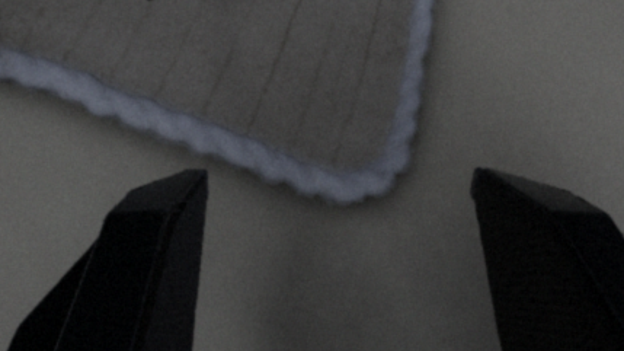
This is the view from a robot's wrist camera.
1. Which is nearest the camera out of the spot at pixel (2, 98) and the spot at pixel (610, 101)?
the spot at pixel (2, 98)
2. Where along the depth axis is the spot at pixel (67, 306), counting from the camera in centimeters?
7.3 cm
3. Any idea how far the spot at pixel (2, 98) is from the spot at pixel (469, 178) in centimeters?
12.8 cm
